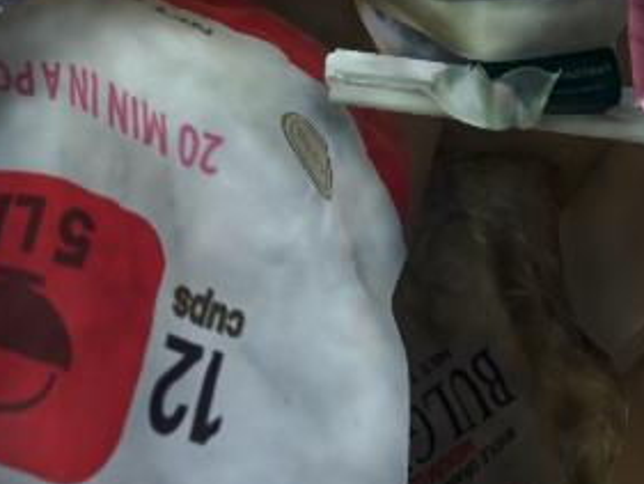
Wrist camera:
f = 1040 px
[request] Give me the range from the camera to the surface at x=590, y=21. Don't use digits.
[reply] two hundred eighty-nine millimetres
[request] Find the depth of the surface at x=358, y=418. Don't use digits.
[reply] two hundred fifty-five millimetres
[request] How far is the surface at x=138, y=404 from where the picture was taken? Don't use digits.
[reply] two hundred thirty-two millimetres
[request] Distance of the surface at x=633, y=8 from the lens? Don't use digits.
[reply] one hundred seventy-six millimetres
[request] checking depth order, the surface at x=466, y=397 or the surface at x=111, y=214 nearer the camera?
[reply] the surface at x=111, y=214
